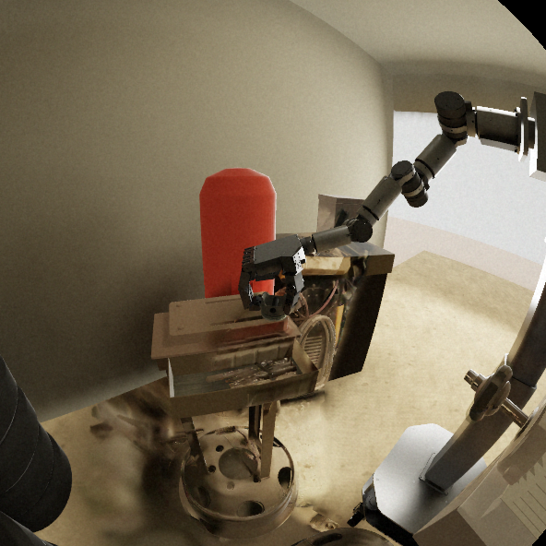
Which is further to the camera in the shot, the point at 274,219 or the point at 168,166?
the point at 168,166

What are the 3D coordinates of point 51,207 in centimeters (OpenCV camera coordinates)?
(-115.8, -37.2, 101.4)

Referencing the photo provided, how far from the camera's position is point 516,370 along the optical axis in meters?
0.513

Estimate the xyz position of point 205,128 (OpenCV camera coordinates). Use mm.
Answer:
(-421, -954, 1512)

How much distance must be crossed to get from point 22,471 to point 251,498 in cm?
103.4

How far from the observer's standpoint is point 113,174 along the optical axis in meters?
1.218

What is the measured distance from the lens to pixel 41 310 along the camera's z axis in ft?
3.575

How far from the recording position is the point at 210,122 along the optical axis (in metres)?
1.521

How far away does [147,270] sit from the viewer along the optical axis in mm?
1536

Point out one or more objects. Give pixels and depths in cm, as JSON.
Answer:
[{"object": "brown metal box", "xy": [231, 312], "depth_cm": 70.3}, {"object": "metal disc", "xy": [491, 401], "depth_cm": 23.3}]

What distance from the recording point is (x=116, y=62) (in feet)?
3.177

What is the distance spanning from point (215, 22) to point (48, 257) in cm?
189.9

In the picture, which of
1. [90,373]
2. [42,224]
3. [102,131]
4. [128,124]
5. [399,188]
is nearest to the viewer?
[399,188]

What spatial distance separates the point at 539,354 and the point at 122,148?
1.996m

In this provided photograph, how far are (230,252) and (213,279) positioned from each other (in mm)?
175

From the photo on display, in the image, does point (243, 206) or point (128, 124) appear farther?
point (128, 124)

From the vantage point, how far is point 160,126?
1312mm

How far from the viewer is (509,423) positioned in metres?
0.511
